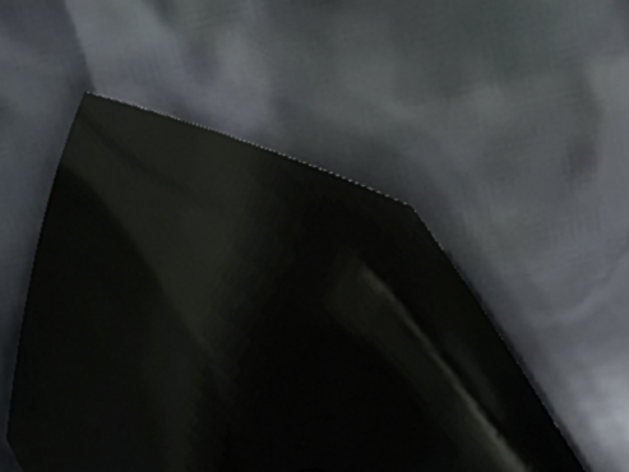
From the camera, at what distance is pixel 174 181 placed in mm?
165

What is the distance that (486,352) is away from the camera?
163 mm

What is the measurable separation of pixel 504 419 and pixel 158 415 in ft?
0.26

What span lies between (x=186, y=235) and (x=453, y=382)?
6.7 cm

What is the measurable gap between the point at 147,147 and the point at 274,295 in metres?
0.04

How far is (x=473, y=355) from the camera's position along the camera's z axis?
163mm

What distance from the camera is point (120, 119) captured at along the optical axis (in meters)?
0.17

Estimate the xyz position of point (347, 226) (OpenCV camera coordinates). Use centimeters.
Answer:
(0.7, -0.2, 16.2)

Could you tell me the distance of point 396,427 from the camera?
0.531 ft

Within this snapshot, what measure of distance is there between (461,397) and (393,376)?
1.6 centimetres

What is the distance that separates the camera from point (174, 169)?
165 mm

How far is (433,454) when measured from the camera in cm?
16.2

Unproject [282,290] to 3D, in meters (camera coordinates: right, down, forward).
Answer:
(-0.007, 0.012, 0.163)

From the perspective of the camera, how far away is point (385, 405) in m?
0.16

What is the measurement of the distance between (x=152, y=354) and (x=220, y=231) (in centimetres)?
3.3

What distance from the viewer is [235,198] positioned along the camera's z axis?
0.16m

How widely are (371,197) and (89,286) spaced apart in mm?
68

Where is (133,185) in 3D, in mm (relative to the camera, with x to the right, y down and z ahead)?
(-41, -11, 167)
